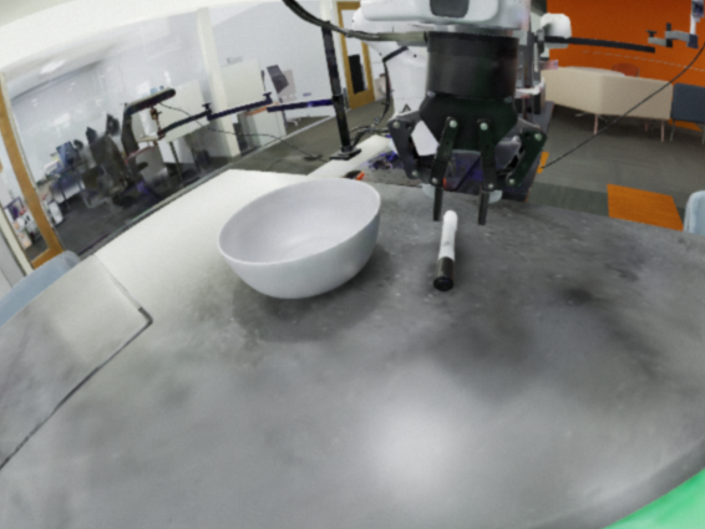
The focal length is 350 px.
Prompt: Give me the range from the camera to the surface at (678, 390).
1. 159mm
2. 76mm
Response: 1

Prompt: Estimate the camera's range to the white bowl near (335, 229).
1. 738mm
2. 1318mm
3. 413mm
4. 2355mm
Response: 3

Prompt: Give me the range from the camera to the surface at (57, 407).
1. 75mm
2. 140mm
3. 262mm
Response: 3

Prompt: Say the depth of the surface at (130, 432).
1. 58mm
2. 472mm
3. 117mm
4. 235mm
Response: 4

